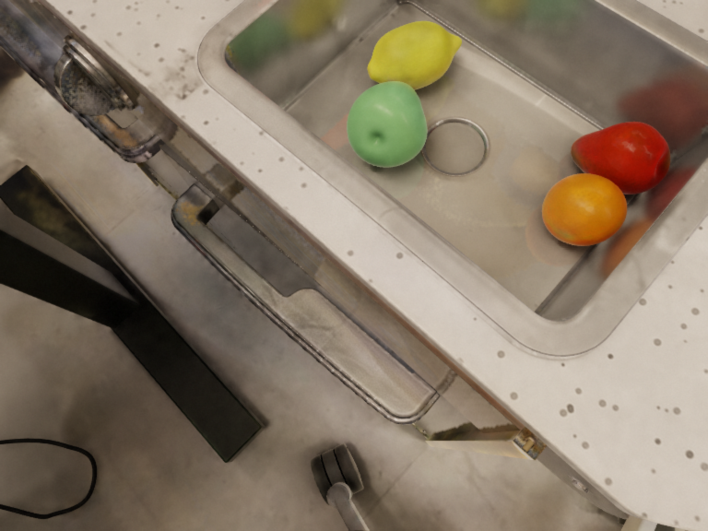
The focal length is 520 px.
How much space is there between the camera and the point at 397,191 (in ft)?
1.060

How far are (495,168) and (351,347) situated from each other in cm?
15.0

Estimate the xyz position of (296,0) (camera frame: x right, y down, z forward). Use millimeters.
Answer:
(-33, -152, 300)

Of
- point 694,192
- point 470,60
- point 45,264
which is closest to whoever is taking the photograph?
point 694,192

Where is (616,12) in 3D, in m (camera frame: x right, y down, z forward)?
(0.138, -0.133, 0.275)

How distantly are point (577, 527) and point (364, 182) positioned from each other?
25.93 inches

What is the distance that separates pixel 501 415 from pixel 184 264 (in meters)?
0.710

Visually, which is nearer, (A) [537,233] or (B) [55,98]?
(A) [537,233]

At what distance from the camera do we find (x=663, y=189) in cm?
27.2

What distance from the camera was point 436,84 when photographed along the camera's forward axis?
347 mm

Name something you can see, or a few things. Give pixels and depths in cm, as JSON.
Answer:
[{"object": "red fruit", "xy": [649, 162], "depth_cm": 27.7}, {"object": "orange fruit", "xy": [585, 204], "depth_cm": 27.4}, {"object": "green pear", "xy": [396, 134], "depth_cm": 29.2}, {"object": "oven knob", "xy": [74, 86], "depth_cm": 33.7}]

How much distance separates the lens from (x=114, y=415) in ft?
2.547

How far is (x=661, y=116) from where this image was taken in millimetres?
297

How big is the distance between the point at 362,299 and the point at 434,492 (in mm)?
552

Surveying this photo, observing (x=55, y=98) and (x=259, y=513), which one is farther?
(x=259, y=513)

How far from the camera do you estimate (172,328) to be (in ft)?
2.524

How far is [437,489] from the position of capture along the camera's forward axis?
2.362 ft

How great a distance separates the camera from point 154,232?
2.853 feet
